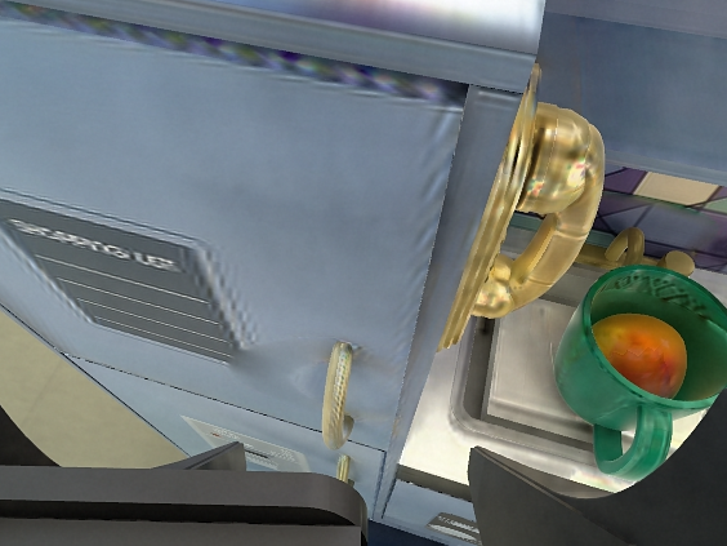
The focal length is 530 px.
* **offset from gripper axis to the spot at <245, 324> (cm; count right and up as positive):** (-5.0, -1.3)
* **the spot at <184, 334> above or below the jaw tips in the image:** above
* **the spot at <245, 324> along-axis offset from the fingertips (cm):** 7.9
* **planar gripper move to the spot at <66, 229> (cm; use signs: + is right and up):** (-11.4, 3.7)
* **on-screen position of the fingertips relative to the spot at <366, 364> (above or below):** below
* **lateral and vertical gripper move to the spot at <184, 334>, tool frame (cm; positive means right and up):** (-9.0, -4.2)
